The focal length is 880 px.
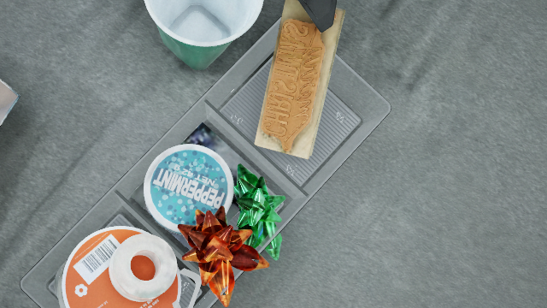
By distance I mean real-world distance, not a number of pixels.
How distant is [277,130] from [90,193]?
6.99 inches

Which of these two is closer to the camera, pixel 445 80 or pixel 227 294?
pixel 227 294

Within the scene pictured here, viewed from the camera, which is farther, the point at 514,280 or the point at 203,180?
the point at 514,280

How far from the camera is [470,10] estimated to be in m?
0.87

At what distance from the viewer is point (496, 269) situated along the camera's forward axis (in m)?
0.82

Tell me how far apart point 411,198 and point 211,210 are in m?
0.20

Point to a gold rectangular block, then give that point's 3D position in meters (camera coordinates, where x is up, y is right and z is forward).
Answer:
(295, 97), at (0.050, 0.019, 0.772)

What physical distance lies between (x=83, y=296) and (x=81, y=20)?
26.3 centimetres

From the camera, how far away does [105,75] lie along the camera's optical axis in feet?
2.66

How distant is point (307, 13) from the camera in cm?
72.5

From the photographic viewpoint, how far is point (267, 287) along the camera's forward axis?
791 millimetres

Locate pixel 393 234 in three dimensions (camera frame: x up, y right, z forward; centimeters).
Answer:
(-7.5, 11.2, 81.4)

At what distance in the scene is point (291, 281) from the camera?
2.608ft

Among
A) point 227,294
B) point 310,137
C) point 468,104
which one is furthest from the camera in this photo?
point 468,104

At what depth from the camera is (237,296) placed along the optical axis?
0.79 m

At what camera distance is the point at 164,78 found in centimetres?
81.6

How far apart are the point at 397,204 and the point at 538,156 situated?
14.9cm

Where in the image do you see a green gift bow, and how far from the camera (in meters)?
[261, 219], 0.765 meters

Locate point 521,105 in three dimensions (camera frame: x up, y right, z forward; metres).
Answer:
(0.047, 0.242, 0.853)
